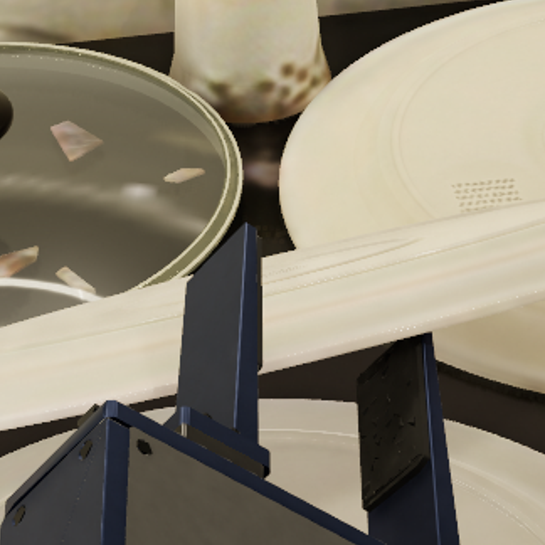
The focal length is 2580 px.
**Find the depth of the white plate seen at [296, 295].**
712 millimetres

**Say how far the white plate seen at [296, 295] is from the small white cup seen at [251, 78].**
386 millimetres

**What's the distance from my viewpoint to the spot at [232, 471]?**
587 millimetres

**How far is the small white cup seen at [251, 78] from where the picture was taken?**
1087 millimetres

**depth of the spot at [253, 313]**
649 millimetres

**Depth to the spot at [273, 266], please.**
874 millimetres

